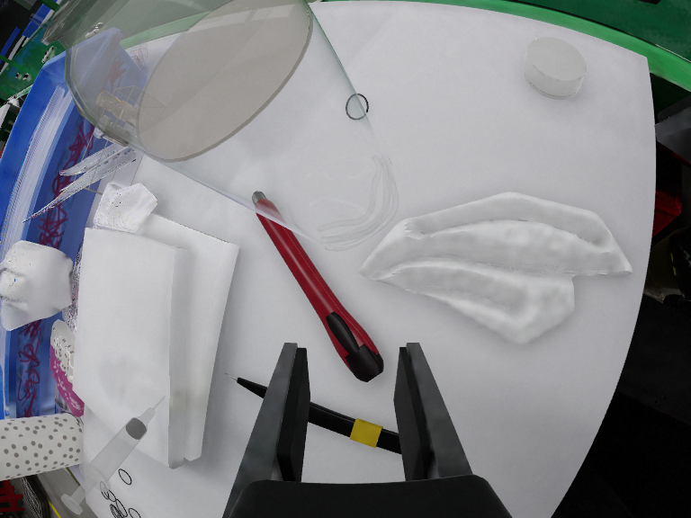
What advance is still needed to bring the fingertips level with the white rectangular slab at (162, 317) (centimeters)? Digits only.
7.0

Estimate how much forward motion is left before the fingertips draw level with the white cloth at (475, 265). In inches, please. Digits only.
2.0

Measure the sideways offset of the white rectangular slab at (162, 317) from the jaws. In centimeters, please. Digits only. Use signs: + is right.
-11.4

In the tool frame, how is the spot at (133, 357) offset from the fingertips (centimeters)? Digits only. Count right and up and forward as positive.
[-14.4, -5.6, 6.4]

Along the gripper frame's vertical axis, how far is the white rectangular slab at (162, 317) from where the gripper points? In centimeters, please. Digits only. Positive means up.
-2.6

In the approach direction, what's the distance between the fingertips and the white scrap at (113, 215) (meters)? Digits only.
0.131

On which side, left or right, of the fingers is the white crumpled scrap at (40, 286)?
left

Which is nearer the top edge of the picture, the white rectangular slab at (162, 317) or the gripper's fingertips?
the white rectangular slab at (162, 317)

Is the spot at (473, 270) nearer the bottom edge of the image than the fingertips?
no

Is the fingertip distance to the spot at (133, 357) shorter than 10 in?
yes

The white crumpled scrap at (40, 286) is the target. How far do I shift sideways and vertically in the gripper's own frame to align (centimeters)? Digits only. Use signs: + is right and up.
[-30.8, -3.9]

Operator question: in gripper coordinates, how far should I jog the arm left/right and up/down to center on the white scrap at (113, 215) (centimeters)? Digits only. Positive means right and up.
[-18.5, 2.5]

